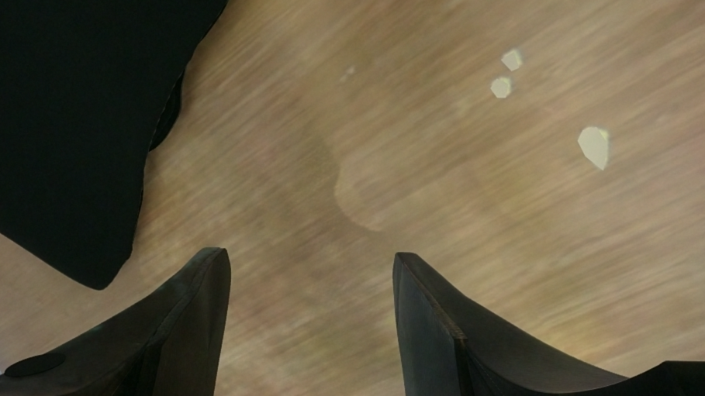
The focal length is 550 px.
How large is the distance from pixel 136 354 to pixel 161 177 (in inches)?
7.54

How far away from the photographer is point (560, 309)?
22.9cm

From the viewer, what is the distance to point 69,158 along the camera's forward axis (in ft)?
0.764

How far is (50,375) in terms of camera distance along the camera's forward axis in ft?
0.241

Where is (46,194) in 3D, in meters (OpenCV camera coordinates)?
(-0.137, -0.001, 0.243)

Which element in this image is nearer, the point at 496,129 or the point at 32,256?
the point at 496,129

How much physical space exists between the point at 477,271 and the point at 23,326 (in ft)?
0.863

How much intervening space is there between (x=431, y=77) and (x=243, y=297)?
0.139m

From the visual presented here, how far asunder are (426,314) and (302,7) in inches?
6.08

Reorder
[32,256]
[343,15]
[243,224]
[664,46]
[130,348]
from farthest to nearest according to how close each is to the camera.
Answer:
1. [32,256]
2. [243,224]
3. [343,15]
4. [664,46]
5. [130,348]

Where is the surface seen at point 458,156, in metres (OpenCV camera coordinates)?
(0.043, -0.017, 0.223)

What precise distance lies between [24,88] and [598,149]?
23.0 cm

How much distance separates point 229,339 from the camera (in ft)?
0.914

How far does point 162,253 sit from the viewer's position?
0.275 meters

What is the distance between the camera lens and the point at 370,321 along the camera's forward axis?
25.4 centimetres

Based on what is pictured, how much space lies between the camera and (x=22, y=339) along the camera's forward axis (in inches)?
12.56

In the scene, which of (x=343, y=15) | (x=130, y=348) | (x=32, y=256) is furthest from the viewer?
(x=32, y=256)

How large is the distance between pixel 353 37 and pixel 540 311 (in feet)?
0.454

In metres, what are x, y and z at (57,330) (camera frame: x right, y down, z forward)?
(-0.169, 0.076, 0.310)

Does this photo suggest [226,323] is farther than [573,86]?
Yes

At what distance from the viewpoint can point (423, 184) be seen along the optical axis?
230 millimetres

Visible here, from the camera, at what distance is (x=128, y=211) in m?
0.241

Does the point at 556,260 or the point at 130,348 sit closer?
the point at 130,348
